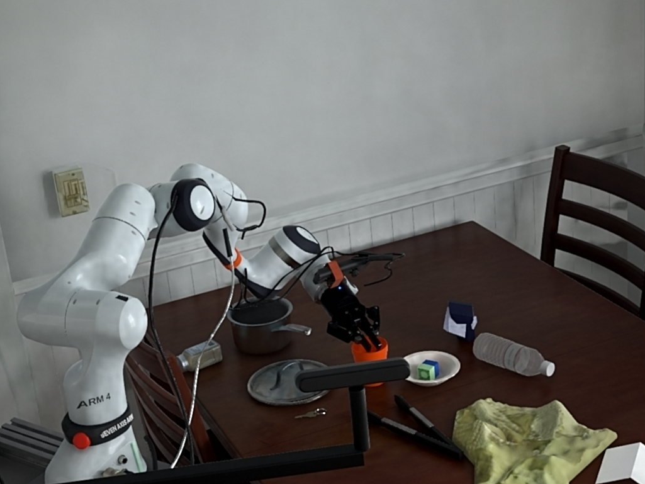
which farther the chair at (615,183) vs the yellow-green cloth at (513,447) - the chair
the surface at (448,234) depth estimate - 359 centimeters
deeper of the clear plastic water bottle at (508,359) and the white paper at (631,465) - the clear plastic water bottle
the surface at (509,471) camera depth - 250 centimeters
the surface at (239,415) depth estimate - 282 centimeters
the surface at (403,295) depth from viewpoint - 327 centimeters
